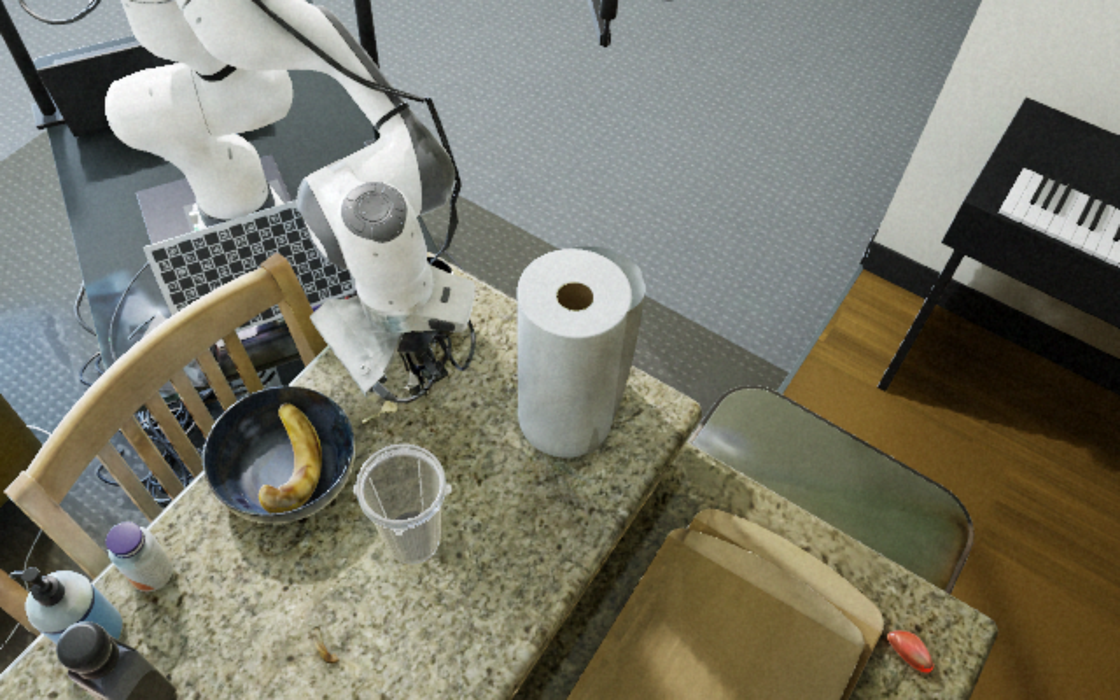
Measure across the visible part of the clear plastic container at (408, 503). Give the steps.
Physical size ≈ 9.2 cm
Opposite edges: (374, 523), (445, 477)
Size in the image = √((445 − 374)² + (523 − 477)²) = 85 px
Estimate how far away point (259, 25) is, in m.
1.03
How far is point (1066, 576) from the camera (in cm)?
226.1
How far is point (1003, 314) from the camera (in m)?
2.59
